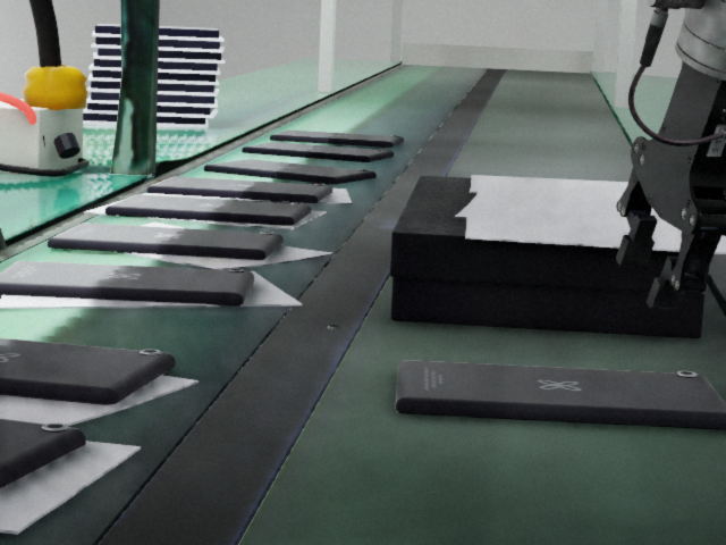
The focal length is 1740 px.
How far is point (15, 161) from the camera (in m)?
2.163
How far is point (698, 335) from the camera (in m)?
1.332
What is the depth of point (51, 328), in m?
1.268
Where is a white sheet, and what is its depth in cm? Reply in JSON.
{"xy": [505, 229], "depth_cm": 135.9}
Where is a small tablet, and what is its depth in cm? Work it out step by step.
Position in the image: (365, 141)
Edge pixels: (271, 135), (402, 141)
Size in pixels = √((402 - 271)² + (141 - 135)²) = 131 px
Real size ≈ 21.9 cm
Distance from the camera = focal length × real size / size in pixels = 1740 × 21.9 / 131 = 290.9 cm
